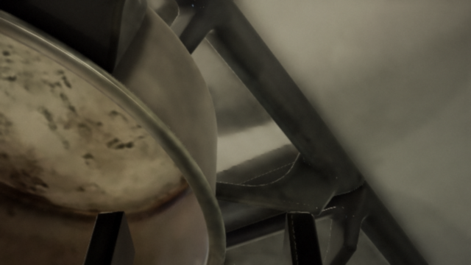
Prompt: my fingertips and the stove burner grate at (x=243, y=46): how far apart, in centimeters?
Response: 7.6cm

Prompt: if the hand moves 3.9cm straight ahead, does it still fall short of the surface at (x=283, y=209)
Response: yes

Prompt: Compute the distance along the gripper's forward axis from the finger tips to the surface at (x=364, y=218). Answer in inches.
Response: 2.5in

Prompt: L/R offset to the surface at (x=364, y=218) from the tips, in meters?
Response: 0.074m right

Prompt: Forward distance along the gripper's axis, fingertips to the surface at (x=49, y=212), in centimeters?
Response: 6.1cm

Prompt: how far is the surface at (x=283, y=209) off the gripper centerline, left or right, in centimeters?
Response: 3.1cm right

